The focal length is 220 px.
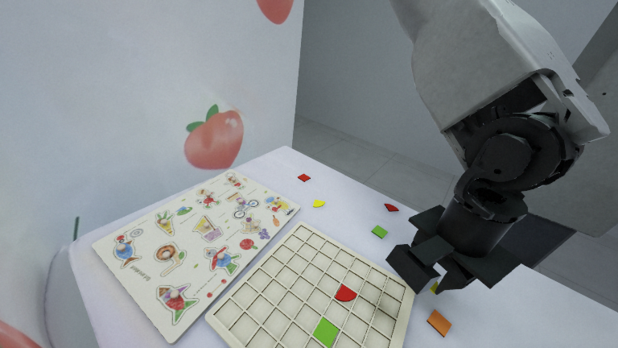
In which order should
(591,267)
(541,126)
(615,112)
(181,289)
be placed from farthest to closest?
(591,267) → (615,112) → (181,289) → (541,126)

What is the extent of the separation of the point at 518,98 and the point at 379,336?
12.57 inches

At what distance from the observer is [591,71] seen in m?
0.37

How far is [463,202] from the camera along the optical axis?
214 millimetres

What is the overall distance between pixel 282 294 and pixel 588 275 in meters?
2.07

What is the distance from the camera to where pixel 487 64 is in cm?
18.8

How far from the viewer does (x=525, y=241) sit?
519mm

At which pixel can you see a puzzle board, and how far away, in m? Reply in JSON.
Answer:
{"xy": [203, 283], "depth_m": 0.308}

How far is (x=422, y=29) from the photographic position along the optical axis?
250 mm

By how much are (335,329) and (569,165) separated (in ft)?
0.94

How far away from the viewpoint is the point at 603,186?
39.7 centimetres

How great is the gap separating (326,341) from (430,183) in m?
2.06

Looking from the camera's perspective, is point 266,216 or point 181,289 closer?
point 181,289

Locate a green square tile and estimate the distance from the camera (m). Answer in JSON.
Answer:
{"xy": [323, 333], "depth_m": 0.271}

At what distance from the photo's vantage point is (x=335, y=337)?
271 millimetres

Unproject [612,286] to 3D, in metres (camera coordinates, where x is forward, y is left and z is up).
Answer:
(1.267, -1.787, -0.660)

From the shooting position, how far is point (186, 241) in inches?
14.25

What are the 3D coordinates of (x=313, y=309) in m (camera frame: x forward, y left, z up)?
(0.294, -0.006, -0.185)

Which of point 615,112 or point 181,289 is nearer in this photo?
point 181,289
